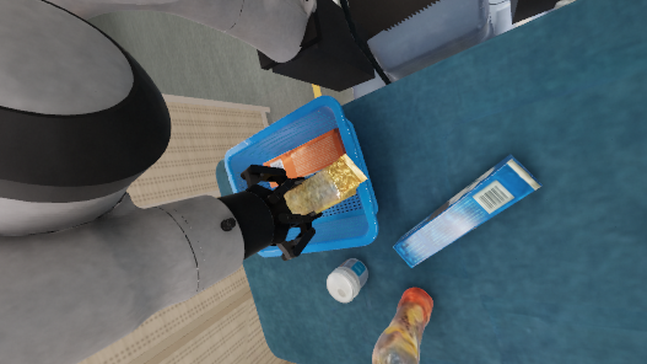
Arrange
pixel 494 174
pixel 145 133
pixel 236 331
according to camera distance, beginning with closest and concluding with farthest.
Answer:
pixel 145 133
pixel 494 174
pixel 236 331

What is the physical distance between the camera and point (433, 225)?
15.08 inches

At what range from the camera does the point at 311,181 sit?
362 mm

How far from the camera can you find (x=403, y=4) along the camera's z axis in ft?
2.967

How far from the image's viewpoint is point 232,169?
23.54 inches

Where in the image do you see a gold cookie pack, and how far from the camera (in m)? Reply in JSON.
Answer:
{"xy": [338, 176], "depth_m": 0.338}

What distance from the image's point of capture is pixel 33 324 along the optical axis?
13.2 centimetres

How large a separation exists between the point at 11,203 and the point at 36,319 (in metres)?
0.061

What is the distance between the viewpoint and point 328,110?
42.9 cm

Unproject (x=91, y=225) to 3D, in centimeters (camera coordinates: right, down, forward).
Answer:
(-15.7, 3.2, 17.7)

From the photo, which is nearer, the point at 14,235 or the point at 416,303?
the point at 14,235

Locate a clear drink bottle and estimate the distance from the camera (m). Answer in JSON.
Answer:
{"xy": [408, 331], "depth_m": 0.358}

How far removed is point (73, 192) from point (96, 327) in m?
0.087

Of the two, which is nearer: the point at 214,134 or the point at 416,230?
the point at 416,230

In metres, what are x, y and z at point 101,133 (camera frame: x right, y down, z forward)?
(-0.100, -0.021, 0.120)

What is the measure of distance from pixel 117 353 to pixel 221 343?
0.356 metres

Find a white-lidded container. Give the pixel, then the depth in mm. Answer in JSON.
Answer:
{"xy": [361, 267], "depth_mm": 521}

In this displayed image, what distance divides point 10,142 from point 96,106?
30 mm

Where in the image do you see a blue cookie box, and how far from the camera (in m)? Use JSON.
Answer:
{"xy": [424, 239], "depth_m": 0.396}

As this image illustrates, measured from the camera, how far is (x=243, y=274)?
1.201 m

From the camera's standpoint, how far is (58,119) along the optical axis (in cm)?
10.9
